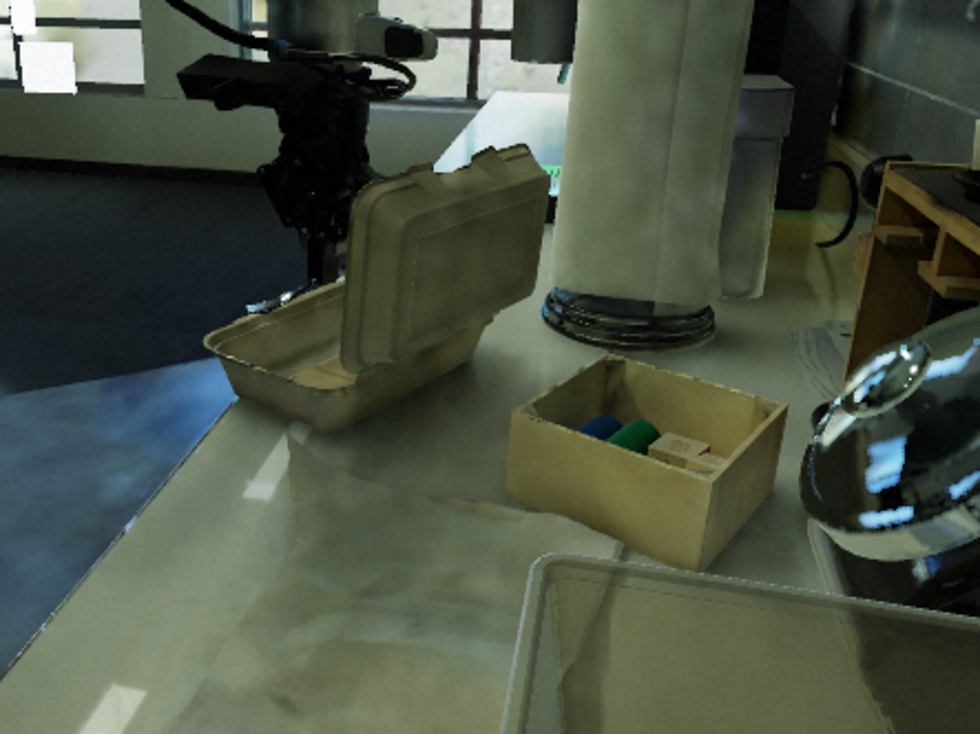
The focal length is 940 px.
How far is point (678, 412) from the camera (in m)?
0.661
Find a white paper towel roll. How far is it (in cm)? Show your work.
Position in the image: (644, 96)
Endpoints: (566, 133), (732, 151)
Size in pixels = sqrt((732 - 566)^2 + (151 - 133)^2) = 167 px
Physical size ≈ 14.4 cm
Depth = focal length * physical size / size in pixels = 940 * 14.4 / 167 = 81.1 cm
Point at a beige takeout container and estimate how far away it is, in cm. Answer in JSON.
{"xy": [405, 257], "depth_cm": 61.8}
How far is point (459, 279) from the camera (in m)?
0.684
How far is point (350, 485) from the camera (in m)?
0.621
